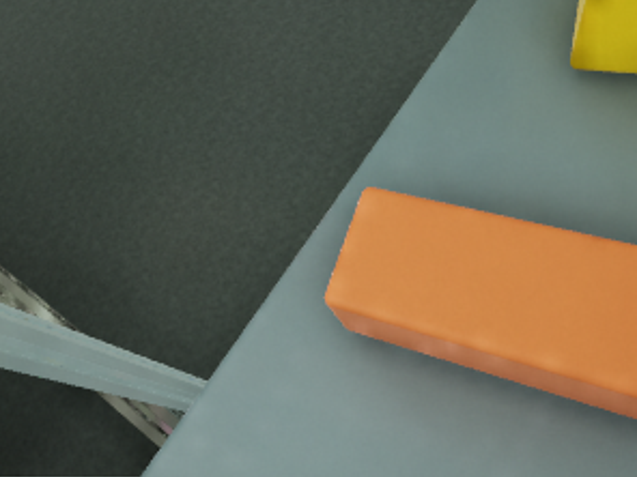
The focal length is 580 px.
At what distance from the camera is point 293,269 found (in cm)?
21.1

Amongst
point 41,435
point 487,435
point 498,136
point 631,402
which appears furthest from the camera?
point 41,435

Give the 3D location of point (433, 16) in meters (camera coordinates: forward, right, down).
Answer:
(1.057, 0.211, -0.409)

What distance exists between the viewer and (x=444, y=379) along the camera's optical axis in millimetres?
184

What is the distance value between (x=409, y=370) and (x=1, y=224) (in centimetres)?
111.9

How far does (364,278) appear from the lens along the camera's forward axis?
166 mm

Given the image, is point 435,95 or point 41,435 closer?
point 435,95

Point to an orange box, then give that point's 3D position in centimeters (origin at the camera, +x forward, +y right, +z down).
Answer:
(579, 329), at (14.7, 6.7, 2.4)

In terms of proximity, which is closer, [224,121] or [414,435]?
[414,435]

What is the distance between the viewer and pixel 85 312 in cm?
98.8

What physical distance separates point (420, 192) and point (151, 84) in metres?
1.05

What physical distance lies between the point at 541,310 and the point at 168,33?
1195 millimetres

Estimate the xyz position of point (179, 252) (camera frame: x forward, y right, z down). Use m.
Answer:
(0.990, -0.238, 0.024)

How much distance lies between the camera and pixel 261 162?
1.02 metres

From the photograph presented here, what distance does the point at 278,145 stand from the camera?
1.03 meters

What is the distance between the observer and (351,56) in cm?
106.4

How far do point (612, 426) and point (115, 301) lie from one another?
36.37 inches

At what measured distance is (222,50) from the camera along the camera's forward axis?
3.756ft
